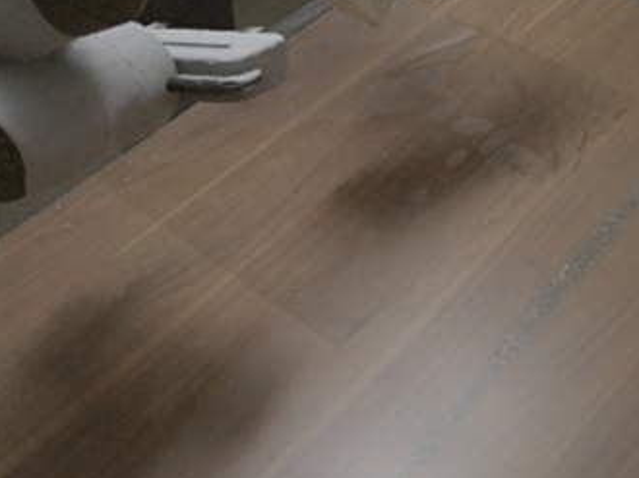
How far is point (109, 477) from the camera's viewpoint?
0.850m

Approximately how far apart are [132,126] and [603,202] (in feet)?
1.724

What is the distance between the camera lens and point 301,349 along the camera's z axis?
945mm

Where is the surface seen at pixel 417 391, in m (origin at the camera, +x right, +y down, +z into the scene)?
(0.083, 0.130, 0.906)

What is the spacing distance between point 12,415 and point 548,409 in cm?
45.0

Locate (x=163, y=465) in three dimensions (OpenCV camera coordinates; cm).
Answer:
(-12.5, 18.2, 85.7)

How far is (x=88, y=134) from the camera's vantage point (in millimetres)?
705

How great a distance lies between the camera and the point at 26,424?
2.922 ft

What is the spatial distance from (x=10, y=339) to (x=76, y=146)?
1.076 ft

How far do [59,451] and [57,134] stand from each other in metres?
0.309

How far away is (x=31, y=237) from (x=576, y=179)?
1.812ft

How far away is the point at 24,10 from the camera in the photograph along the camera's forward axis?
2.129ft

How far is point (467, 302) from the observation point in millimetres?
981

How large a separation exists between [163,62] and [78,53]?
0.068 m

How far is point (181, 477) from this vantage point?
0.849 metres

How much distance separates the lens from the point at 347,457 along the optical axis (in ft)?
2.818

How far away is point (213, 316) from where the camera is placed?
3.203ft

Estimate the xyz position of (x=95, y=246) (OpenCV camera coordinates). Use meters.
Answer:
(-0.219, 0.008, 1.049)
